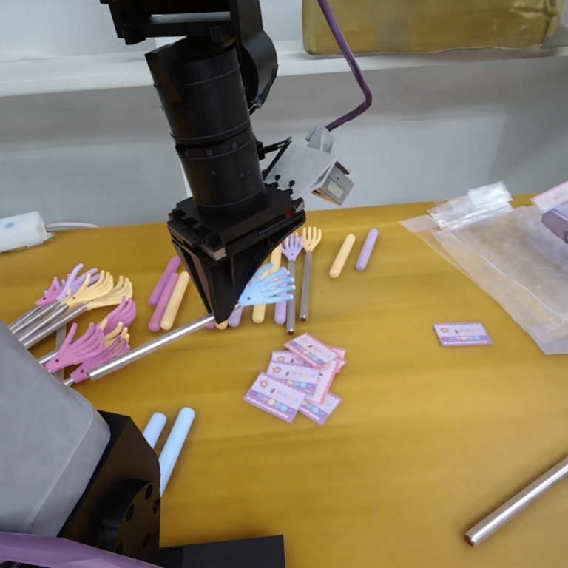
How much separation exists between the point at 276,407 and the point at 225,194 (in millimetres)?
198

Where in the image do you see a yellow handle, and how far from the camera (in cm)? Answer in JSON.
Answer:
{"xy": [168, 325], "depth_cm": 45.3}

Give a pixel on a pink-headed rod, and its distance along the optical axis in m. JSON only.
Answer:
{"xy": [68, 351], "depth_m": 0.399}

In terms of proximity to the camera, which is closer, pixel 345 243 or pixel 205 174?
pixel 205 174

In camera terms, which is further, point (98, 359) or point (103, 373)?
point (98, 359)

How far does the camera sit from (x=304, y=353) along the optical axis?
407 mm

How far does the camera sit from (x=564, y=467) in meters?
0.299

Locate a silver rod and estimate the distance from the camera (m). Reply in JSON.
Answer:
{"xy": [487, 523], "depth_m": 0.272}

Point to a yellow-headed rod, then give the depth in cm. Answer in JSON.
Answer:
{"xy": [96, 289], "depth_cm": 48.9}

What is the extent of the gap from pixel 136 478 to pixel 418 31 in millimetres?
604

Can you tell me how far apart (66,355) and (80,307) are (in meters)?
0.086

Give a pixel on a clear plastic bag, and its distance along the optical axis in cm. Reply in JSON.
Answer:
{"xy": [485, 271], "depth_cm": 50.0}

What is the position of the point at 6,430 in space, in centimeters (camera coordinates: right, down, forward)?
(-8.3, 4.4, 11.8)

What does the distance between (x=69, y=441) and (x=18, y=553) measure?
0.036 metres

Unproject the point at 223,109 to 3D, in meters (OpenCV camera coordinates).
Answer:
(-0.039, -0.112, 0.252)

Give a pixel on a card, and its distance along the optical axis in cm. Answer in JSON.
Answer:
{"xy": [285, 373], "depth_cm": 39.2}

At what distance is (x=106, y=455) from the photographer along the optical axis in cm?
15.5

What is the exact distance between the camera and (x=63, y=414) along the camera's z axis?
13.8cm

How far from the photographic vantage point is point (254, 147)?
0.287 m

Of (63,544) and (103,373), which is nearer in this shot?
(63,544)

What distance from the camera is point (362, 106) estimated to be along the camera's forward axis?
0.324m

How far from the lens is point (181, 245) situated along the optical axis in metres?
0.315

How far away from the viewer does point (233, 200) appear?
289 millimetres
